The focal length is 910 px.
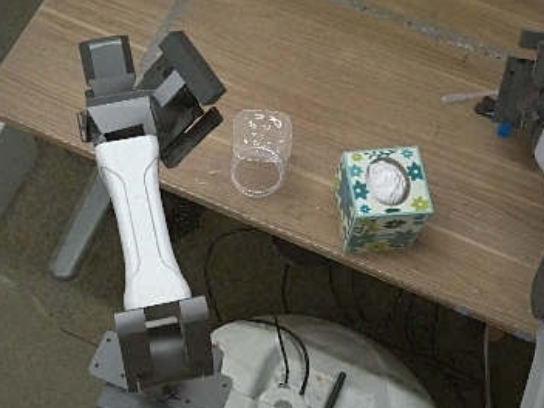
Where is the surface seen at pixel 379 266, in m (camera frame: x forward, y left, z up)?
(1.407, -0.164, -0.096)

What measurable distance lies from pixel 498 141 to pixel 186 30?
55.7 centimetres

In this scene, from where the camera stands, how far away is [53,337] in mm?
2185

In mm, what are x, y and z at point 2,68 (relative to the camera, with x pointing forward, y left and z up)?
(1504, 448, 225)

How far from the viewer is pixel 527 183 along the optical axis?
1.49 meters

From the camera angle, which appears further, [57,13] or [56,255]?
[56,255]

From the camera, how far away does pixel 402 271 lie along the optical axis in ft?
4.62

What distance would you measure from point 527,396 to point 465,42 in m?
0.70

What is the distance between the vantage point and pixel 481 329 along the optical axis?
88.69 inches

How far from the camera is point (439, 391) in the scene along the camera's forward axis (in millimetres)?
2212

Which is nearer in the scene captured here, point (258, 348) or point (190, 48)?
point (190, 48)

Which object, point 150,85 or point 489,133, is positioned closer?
point 150,85

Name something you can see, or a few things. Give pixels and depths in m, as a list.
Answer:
- floral tissue box (365, 214): 1.297 m
- white tissue (387, 181): 1.313 m
- clear plastic container (266, 155): 1.330 m

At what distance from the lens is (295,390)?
179.0cm

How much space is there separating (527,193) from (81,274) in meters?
1.19

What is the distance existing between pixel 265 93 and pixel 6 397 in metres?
1.06

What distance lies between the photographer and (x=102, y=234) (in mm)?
2313

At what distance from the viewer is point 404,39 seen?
1.60 meters
